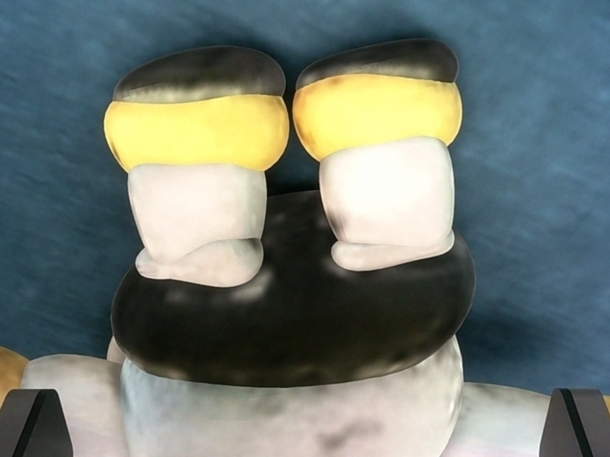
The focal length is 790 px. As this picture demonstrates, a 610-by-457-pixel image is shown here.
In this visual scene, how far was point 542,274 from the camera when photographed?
0.21m

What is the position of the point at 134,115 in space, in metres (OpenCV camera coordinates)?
(-0.033, -0.022, 0.156)

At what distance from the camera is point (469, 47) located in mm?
178

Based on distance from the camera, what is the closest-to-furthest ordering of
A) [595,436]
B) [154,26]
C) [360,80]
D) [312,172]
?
[595,436]
[360,80]
[154,26]
[312,172]

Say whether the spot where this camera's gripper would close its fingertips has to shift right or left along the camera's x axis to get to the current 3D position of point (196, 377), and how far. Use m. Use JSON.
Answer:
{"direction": "left", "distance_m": 0.023}

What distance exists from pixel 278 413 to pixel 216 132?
57 millimetres

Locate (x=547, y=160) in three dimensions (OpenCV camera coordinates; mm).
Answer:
(60, -17, 194)

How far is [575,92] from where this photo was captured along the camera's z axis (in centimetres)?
18.4

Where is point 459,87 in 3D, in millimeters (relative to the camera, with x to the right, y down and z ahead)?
(36, -33, 184)

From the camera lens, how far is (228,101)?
0.15 m

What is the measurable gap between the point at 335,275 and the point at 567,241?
7.9 cm

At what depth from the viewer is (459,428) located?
0.610 feet

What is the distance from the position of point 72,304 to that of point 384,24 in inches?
4.53

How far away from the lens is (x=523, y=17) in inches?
6.85

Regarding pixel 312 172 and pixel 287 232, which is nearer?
pixel 287 232

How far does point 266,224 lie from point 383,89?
4.2 centimetres

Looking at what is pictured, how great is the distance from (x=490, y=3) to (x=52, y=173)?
0.11 m

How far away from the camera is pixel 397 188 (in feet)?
0.52

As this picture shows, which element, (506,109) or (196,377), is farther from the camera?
(506,109)

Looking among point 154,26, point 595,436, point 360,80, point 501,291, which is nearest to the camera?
point 595,436

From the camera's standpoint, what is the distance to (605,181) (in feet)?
0.65

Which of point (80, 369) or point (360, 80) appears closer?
point (360, 80)

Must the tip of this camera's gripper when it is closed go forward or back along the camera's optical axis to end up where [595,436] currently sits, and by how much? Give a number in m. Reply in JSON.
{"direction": "back", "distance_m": 0.023}

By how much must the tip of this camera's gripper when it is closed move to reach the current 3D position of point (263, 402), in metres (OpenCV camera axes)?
(-0.009, 0.004, 0.016)

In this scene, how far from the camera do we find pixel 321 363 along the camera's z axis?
158mm

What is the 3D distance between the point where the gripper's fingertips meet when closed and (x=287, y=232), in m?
0.04

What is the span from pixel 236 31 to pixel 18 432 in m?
0.10
